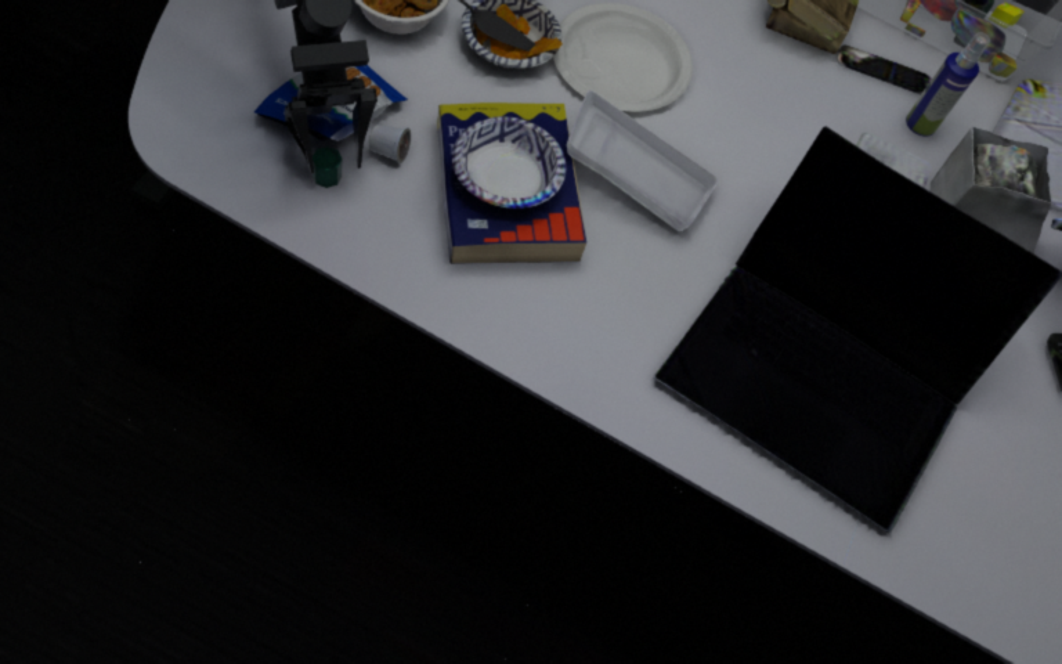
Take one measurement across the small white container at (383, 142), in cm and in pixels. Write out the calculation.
True size ≈ 5.5 cm
Edge pixels: (369, 141), (409, 145)
Apparent size = √((409 - 369)² + (145 - 141)²) = 40 px
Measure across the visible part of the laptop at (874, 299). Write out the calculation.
True size ≈ 39.0 cm
Edge pixels: (771, 454), (942, 199)
Apparent size = √((942 - 771)² + (454 - 199)²) = 307 px
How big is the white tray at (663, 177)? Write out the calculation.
True size ≈ 22.0 cm
Edge pixels: (575, 119), (702, 207)
Apparent size = √((702 - 575)² + (207 - 119)²) = 155 px
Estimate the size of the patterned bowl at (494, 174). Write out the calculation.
True size ≈ 15.3 cm
Edge pixels: (452, 162), (565, 162)
Apparent size = 565 - 452 = 113 px
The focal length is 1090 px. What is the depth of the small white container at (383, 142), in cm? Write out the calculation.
Distance = focal length · true size / apparent size = 1090 · 5.5 / 40 = 149.9 cm
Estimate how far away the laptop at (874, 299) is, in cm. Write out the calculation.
Distance = focal length · true size / apparent size = 1090 · 39.0 / 307 = 138.5 cm
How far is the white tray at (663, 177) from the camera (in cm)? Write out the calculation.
Distance = focal length · true size / apparent size = 1090 · 22.0 / 155 = 154.7 cm
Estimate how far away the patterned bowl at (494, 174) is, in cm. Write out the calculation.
Distance = focal length · true size / apparent size = 1090 · 15.3 / 113 = 147.6 cm
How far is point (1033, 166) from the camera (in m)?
1.536
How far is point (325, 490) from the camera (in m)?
2.040
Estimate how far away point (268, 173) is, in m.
1.477
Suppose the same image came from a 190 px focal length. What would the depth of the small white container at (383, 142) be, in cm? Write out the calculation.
Distance = focal length · true size / apparent size = 190 · 5.5 / 40 = 26.1 cm
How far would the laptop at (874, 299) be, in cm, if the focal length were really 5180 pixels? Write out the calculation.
Distance = focal length · true size / apparent size = 5180 · 39.0 / 307 = 658.0 cm
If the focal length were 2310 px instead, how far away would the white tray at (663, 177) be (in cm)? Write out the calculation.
Distance = focal length · true size / apparent size = 2310 · 22.0 / 155 = 327.9 cm
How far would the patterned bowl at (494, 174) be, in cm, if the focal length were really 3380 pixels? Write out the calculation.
Distance = focal length · true size / apparent size = 3380 · 15.3 / 113 = 457.6 cm
